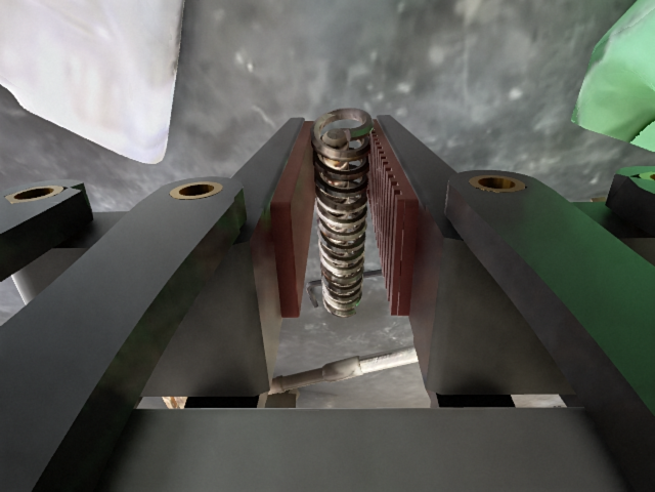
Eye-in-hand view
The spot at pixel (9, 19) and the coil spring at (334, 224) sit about 0.108 m from each other.
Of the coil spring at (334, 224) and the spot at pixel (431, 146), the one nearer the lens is the coil spring at (334, 224).
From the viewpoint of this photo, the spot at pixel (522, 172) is 0.169 m away.
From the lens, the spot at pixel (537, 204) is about 0.038 m away.
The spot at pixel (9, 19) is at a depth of 0.108 m.
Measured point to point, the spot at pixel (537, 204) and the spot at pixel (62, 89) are 0.140 m apart.
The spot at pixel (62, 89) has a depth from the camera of 0.121 m.
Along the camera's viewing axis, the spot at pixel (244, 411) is 0.023 m out.
